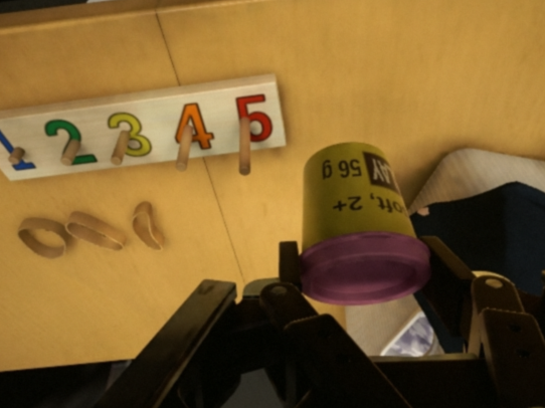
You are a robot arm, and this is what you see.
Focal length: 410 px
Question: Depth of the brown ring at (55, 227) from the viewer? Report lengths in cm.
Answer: Approx. 37.1 cm.

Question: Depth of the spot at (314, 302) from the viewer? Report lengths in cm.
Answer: Approx. 49.3 cm.

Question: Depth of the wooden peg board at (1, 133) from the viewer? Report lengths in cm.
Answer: Approx. 28.9 cm.

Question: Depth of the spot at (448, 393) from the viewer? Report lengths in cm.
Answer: Approx. 8.3 cm.

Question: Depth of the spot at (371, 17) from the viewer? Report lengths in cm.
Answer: Approx. 24.8 cm.

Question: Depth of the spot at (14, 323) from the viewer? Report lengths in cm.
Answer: Approx. 50.6 cm.

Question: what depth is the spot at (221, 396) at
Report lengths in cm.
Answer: Approx. 11.3 cm.

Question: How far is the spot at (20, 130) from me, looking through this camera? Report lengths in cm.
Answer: Approx. 28.8 cm.

